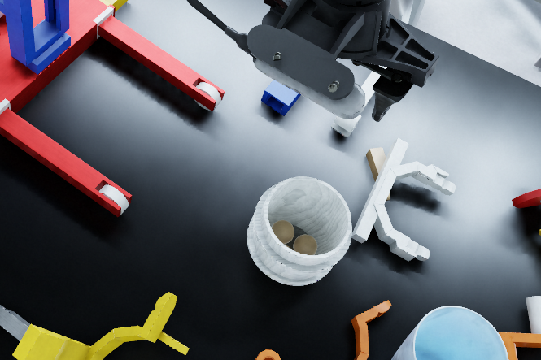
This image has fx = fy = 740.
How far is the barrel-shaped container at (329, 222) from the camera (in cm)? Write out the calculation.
True size ~ 9.0 cm
Opposite edges: (260, 268), (337, 191)
Apparent size = sqrt((337 - 260)**2 + (268 - 191)**2) = 109 px
Distance from the camera = focal length * true size / apparent size = 740 * 9.0 / 109 = 61.1 cm
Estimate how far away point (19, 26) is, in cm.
59.8
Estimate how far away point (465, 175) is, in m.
0.736
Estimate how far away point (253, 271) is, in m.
0.640
